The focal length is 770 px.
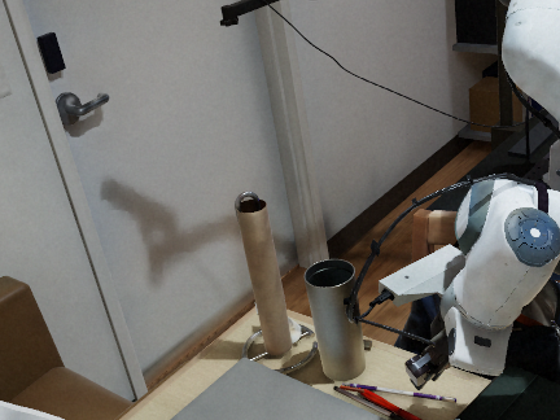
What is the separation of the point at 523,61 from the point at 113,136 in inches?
57.74

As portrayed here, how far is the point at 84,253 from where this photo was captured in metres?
2.09

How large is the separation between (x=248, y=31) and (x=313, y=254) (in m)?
0.89

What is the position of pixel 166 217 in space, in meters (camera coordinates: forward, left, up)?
(2.427, 0.353, -0.022)

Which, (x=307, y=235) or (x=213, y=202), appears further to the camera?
(x=307, y=235)

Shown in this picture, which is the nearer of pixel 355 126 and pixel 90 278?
pixel 90 278

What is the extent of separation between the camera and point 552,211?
0.92 m

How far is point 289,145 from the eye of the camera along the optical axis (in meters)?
2.73

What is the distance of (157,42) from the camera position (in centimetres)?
226.4

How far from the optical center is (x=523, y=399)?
113.9 centimetres

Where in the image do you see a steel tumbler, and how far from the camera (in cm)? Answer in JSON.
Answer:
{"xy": [332, 335], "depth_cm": 121.2}

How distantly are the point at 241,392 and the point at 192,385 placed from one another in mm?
110

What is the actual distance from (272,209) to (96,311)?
2.831ft

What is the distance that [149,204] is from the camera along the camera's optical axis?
7.754 ft

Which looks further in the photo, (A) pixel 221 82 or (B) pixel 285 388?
(A) pixel 221 82

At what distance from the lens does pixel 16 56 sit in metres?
1.83

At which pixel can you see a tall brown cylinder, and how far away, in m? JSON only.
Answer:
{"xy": [261, 232], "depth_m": 1.214}

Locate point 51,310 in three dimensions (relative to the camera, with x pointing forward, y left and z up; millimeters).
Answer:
(2047, 598, -263)

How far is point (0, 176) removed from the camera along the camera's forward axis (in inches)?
73.27

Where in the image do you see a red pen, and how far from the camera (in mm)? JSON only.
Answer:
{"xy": [397, 411], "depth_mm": 1167}
